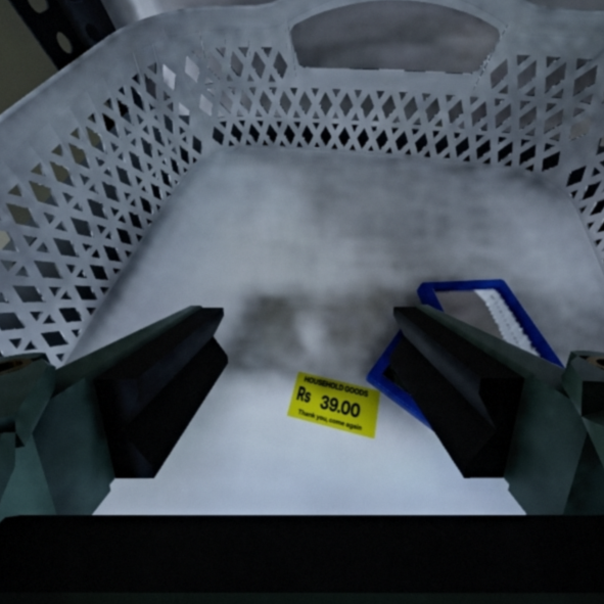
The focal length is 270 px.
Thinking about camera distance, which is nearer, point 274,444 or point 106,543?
point 106,543

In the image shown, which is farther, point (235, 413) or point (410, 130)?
point (410, 130)

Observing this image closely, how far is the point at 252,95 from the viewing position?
167 millimetres

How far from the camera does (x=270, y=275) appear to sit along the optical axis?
5.54 inches

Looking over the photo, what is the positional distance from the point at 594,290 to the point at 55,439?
0.20 metres

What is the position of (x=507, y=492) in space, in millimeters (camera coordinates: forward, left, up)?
(91, -71, -66)

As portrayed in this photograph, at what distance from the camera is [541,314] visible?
12.1 cm

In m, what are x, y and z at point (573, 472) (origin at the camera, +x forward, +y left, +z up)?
(0.037, -0.038, -0.024)

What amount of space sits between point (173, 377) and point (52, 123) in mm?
121

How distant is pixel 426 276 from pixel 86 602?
0.14 m

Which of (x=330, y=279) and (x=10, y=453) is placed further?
(x=330, y=279)

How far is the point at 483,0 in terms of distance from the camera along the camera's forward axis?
12.0cm

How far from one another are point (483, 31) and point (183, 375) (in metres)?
0.25

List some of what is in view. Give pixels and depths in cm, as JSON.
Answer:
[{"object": "white basket", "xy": [285, 266], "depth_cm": 14.3}]

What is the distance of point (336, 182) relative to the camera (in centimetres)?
17.2

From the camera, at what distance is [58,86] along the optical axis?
4.41 inches

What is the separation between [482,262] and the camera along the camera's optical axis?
0.448 ft

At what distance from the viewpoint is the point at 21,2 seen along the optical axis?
166mm
